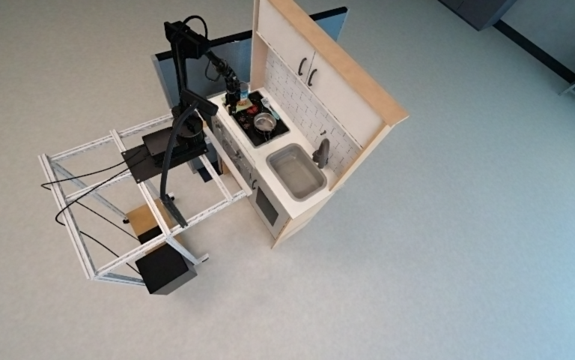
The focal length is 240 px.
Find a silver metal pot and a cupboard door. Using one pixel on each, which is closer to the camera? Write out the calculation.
Silver metal pot: pixel (266, 122), depth ≈ 106.9 cm
Cupboard door: pixel (327, 78), depth ≈ 71.0 cm
Depths: 71.0 < 106.9
Closer to the camera: cupboard door
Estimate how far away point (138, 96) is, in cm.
182.5
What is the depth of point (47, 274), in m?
1.243
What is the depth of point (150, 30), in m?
2.159
